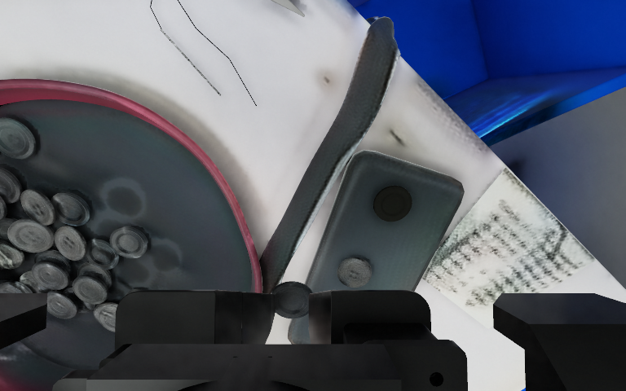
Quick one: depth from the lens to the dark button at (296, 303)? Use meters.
0.144m.
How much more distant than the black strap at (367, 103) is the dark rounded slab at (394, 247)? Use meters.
0.028m.
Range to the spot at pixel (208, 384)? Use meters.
0.039m.
